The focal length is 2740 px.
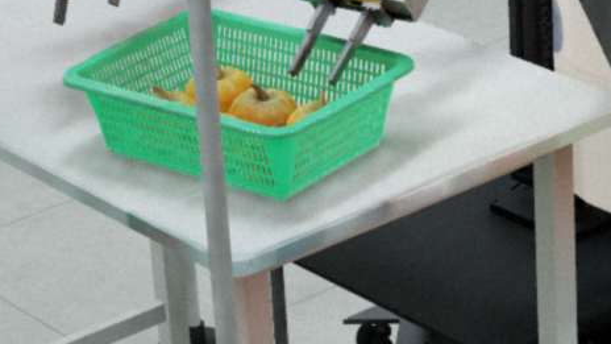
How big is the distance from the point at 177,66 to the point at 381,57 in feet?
0.909

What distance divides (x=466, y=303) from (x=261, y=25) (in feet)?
1.990

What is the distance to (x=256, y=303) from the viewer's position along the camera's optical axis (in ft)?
9.884

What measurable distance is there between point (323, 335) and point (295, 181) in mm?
1312

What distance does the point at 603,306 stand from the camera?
3.635 meters

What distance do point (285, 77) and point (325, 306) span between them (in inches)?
48.17

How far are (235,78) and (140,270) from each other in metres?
1.397

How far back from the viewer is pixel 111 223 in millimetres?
4756

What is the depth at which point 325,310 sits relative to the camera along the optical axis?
14.457ft

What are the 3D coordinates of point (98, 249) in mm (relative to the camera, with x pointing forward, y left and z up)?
(4663, 354, -132)

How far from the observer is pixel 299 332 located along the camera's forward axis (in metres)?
4.342

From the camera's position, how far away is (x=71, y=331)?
439.5 cm

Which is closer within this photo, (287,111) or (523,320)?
(287,111)

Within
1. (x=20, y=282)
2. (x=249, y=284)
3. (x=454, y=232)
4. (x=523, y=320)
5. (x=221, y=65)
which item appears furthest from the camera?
(x=20, y=282)

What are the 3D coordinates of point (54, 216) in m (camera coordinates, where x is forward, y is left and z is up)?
(4.795, 0.440, -0.078)

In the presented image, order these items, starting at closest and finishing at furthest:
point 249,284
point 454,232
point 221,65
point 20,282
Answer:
point 249,284, point 221,65, point 454,232, point 20,282

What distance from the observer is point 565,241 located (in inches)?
130.15

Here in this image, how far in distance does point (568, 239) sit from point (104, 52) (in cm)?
60.4

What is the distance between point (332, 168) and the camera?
309.9 centimetres

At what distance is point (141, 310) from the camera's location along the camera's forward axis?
406.3 cm

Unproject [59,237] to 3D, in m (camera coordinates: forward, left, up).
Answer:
(4.715, 0.423, -0.113)

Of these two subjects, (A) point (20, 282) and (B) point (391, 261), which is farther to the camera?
(A) point (20, 282)

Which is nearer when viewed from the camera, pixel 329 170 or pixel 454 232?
pixel 329 170
